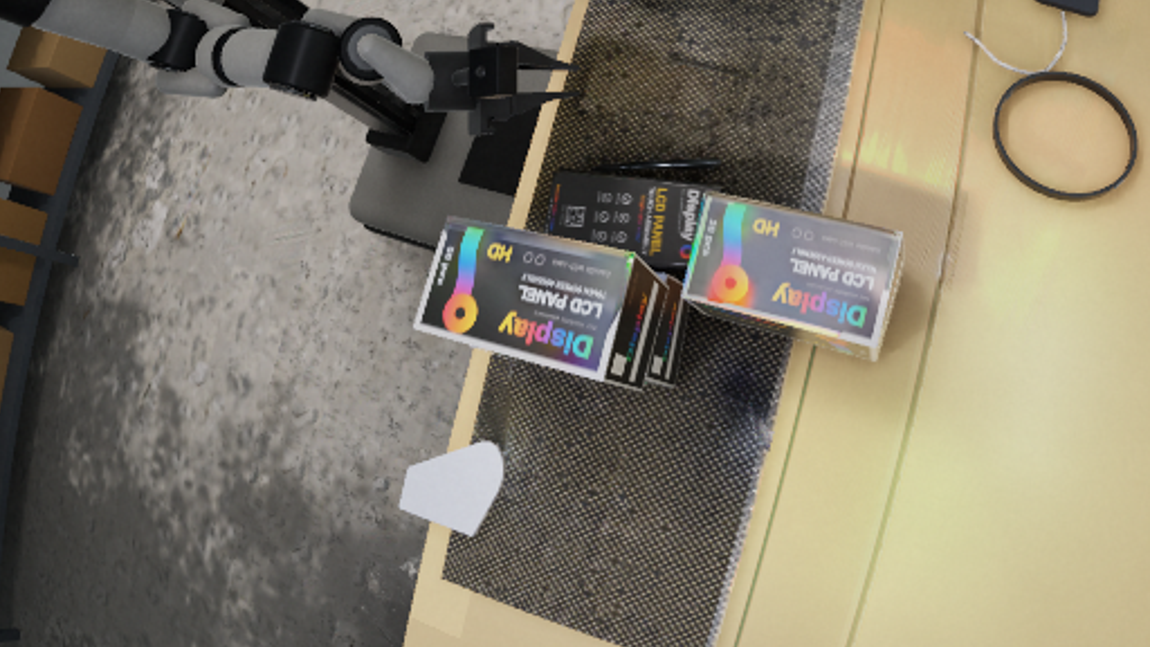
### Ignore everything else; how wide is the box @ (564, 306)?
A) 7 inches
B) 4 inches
B

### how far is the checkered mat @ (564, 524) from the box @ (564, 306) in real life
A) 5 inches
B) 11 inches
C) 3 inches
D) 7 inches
B

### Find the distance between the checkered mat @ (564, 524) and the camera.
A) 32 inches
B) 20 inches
A

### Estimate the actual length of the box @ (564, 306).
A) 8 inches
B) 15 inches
A

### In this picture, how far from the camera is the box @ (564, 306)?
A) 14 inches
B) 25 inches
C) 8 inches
B

